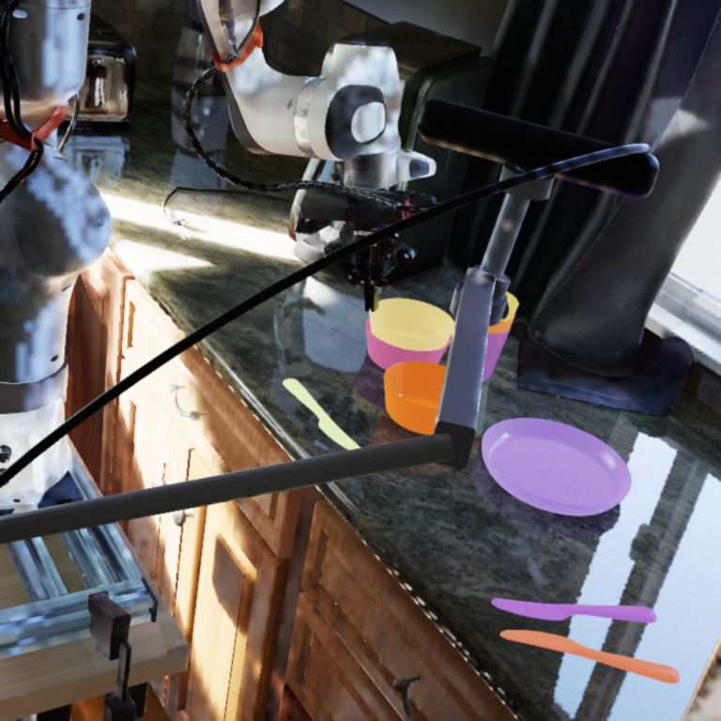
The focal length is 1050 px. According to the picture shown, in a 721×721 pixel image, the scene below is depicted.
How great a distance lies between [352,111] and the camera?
4.005 ft

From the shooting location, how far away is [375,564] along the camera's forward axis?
1.18 meters

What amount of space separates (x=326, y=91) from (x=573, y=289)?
48.8cm

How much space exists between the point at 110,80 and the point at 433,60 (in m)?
0.78

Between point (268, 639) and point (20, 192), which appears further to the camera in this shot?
point (268, 639)

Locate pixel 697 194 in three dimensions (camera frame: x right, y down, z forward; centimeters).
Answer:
(43.8, -21.5, 136.2)

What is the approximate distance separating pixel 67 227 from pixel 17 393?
0.751ft

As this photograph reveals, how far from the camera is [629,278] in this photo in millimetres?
1424

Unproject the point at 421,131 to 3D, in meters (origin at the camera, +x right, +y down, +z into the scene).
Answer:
(0.044, -0.166, 0.762)

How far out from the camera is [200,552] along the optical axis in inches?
63.29

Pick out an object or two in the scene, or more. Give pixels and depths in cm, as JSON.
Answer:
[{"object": "yellow-green knife", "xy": [329, 427], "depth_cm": 128.2}, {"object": "yellow bowl", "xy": [413, 327], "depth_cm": 150.2}, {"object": "orange knife", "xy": [559, 644], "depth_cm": 101.5}, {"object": "purple plate", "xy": [538, 468], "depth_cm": 127.9}]

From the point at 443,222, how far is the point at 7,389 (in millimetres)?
860

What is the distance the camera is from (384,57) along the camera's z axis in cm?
128.0

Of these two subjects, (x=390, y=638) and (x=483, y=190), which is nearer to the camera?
(x=483, y=190)

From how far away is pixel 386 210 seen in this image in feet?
4.19

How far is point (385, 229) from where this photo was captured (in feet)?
1.95

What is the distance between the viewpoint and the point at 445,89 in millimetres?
1565

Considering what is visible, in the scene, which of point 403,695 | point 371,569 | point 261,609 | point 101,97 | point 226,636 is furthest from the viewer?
point 101,97
